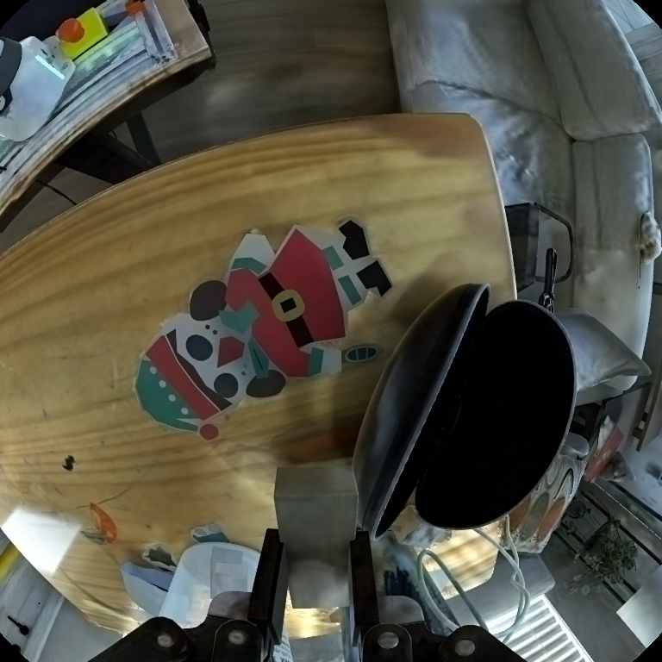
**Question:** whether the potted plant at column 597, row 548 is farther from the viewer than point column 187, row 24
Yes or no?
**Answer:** Yes

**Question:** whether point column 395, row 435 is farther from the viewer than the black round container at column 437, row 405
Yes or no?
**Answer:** No

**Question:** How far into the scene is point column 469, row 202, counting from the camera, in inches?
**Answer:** Maybe 6.4 inches.

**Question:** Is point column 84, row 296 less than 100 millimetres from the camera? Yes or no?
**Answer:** No

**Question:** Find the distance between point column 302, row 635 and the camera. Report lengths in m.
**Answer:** Depth: 0.254 metres.

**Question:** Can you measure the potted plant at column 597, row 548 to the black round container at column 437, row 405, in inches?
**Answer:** Somewhere around 57.0 inches.

